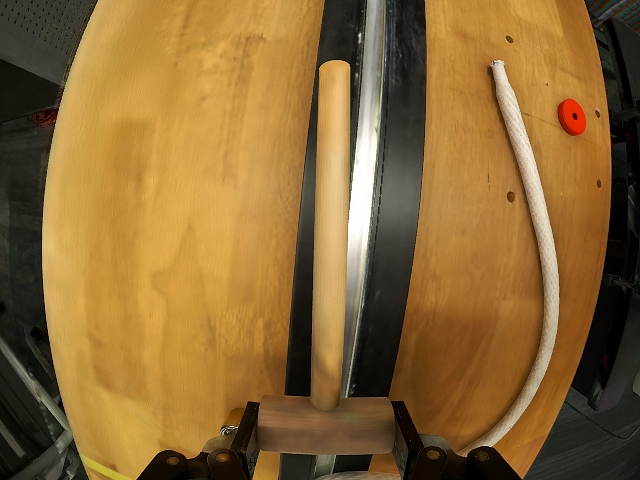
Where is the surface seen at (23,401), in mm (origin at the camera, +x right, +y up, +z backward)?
(-889, -484, -496)

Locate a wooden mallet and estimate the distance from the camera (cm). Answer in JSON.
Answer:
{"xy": [364, 417], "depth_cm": 11.9}

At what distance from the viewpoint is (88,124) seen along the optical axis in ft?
0.706

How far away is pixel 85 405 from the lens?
23.8cm

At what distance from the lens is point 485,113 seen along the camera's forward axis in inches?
8.43

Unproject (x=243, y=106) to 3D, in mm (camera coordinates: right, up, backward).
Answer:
(-60, 104, -215)

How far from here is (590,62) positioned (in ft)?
0.676

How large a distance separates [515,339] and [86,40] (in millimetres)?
533

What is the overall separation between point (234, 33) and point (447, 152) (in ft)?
0.670

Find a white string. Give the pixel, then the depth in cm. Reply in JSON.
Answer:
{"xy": [550, 302], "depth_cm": 21.3}

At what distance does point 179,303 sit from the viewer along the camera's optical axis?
227mm

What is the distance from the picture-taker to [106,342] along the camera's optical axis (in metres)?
0.231

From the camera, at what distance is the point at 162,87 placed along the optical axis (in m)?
0.213

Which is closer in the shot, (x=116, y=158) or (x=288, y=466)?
(x=288, y=466)

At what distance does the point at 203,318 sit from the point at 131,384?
120 millimetres

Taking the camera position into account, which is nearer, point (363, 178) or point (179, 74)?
point (363, 178)

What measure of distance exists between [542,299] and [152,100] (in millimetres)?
394

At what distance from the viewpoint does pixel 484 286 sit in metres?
0.225

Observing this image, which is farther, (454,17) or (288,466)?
(454,17)
